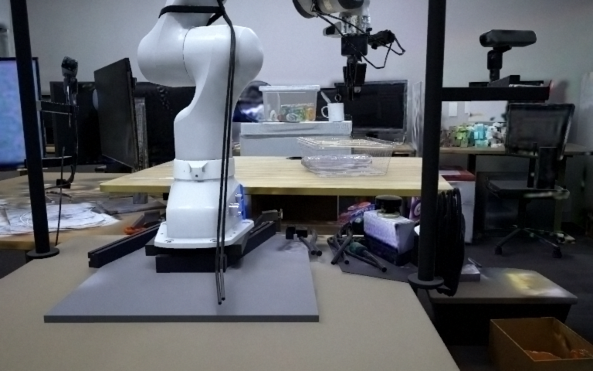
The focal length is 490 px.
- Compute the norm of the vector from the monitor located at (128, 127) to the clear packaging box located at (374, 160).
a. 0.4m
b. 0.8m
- b
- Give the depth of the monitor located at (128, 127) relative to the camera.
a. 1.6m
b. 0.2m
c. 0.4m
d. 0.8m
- a
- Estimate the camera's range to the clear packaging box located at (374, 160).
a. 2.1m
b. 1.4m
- b
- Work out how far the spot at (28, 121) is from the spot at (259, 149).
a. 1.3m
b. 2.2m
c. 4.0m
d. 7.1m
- a
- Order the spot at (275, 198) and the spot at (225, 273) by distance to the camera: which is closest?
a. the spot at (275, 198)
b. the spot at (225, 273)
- b
